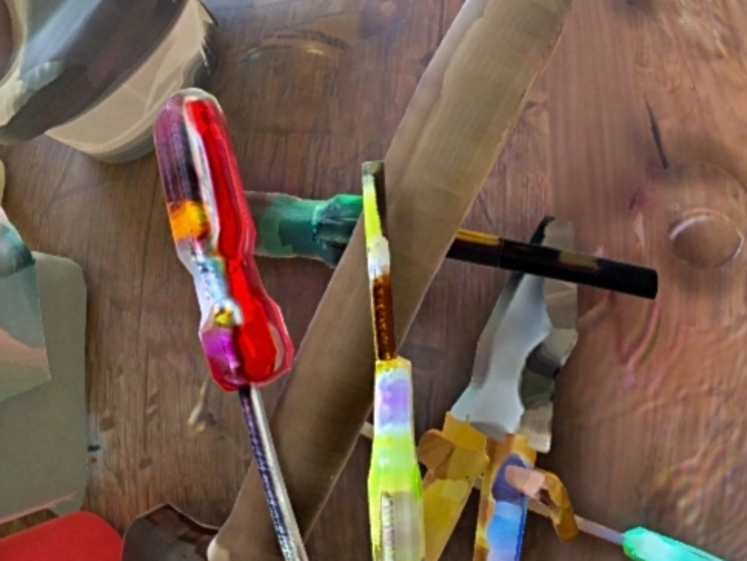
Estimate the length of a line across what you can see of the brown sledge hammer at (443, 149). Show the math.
True span: about 2.6 cm
Edges: (399, 126), (488, 172)
Span in the image = sqrt((488 - 399)^2 + (172 - 126)^2) = 100 px
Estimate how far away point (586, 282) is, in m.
0.140
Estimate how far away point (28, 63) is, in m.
0.109
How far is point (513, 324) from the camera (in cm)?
15.3
